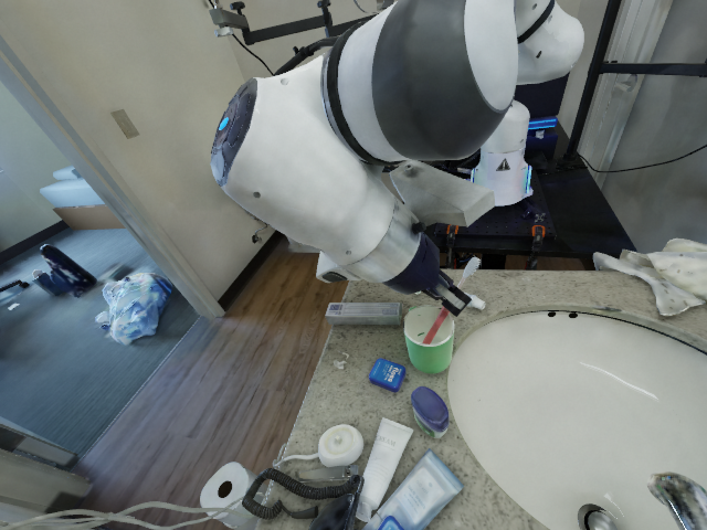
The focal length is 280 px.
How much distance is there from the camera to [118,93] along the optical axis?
137.3 cm

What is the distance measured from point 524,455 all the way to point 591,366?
0.699 ft

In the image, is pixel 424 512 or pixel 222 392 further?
pixel 222 392

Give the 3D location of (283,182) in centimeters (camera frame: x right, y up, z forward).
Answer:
(-4.3, 5.3, 18.2)

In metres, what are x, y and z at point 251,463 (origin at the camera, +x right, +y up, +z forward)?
(-0.416, -0.826, 1.206)

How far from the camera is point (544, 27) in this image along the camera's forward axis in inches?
19.34

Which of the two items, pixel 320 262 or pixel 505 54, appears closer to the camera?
pixel 505 54

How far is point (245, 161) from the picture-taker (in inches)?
6.79

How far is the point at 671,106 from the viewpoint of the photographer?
0.95 m

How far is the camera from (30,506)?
1.13 meters

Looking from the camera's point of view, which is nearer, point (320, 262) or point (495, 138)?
point (320, 262)

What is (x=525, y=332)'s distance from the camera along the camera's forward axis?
0.53m

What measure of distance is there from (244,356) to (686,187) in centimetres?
208.5

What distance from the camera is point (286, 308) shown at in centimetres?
187.7

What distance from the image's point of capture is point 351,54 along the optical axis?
0.18m

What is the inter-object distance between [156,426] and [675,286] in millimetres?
1951

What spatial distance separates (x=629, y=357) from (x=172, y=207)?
1.94 metres
